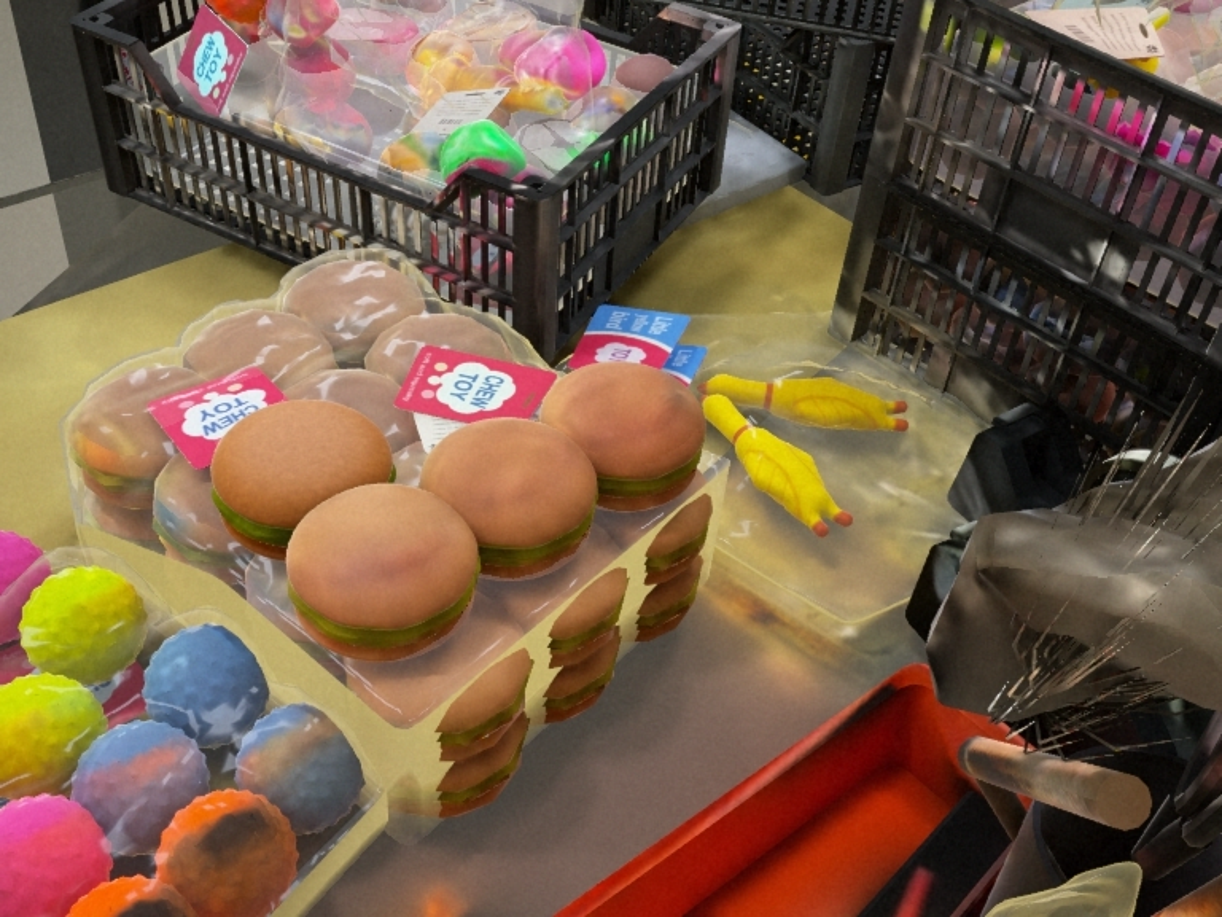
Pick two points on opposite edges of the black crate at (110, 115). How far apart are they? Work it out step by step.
Actual span: about 46.5 cm
Opposite edges: (106, 181), (720, 183)
Span in the image = sqrt((720 - 106)^2 + (183 - 181)^2) = 614 px
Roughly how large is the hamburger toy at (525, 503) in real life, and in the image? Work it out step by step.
Actual span: about 8.5 cm
Opposite edges: (468, 423), (563, 557)
Span in the image = sqrt((563 - 468)^2 + (557 - 423)^2) = 164 px
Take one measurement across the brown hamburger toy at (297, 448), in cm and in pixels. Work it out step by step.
Actual span: about 8.3 cm
Opposite edges: (213, 502), (357, 412)
Span in the image = sqrt((357 - 213)^2 + (502 - 412)^2) = 170 px
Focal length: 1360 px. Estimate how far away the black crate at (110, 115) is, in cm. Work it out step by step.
Depth = focal length * actual span / span in the image = 1360 * 46.5 / 614 = 103.0 cm
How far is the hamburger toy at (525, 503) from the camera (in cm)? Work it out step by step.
Depth = focal length * actual span / span in the image = 1360 * 8.5 / 164 = 70.5 cm
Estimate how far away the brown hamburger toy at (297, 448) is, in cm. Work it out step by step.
Depth = focal length * actual span / span in the image = 1360 * 8.3 / 170 = 66.4 cm
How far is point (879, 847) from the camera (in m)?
0.680
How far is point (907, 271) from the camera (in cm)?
93.0
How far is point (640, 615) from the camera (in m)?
0.747
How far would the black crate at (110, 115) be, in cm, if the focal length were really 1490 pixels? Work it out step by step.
Depth = focal length * actual span / span in the image = 1490 * 46.5 / 614 = 112.8 cm
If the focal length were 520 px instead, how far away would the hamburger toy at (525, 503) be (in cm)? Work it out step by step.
Depth = focal length * actual span / span in the image = 520 * 8.5 / 164 = 27.0 cm
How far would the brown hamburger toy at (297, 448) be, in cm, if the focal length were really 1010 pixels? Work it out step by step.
Depth = focal length * actual span / span in the image = 1010 * 8.3 / 170 = 49.3 cm
